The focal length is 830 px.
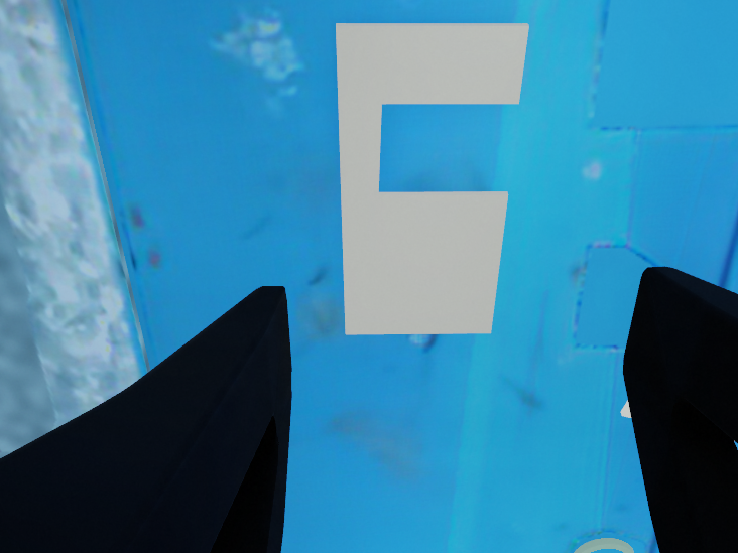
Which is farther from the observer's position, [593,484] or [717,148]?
[593,484]

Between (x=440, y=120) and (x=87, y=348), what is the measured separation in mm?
52

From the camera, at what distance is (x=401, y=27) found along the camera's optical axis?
8.2 centimetres

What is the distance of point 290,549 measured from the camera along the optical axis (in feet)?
0.427

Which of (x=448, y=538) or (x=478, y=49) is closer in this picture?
(x=478, y=49)

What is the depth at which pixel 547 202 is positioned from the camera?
0.096 meters

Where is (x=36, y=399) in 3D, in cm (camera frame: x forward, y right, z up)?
(10.9, -4.4, -1.6)

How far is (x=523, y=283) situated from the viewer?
102 mm

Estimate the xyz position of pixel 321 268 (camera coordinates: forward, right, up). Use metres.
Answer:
(0.101, -0.006, 0.001)

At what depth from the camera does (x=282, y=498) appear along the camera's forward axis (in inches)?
3.36

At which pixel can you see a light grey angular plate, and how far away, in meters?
(402, 261), 0.097 meters

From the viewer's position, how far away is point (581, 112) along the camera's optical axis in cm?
8.9

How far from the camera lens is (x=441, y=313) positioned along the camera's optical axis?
101 mm

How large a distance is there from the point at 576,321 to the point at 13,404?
74 mm

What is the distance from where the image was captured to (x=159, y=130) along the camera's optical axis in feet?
0.297

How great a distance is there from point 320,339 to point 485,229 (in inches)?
1.06

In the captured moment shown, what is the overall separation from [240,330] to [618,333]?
56mm

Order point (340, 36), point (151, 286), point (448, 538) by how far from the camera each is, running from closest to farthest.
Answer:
point (340, 36) < point (151, 286) < point (448, 538)
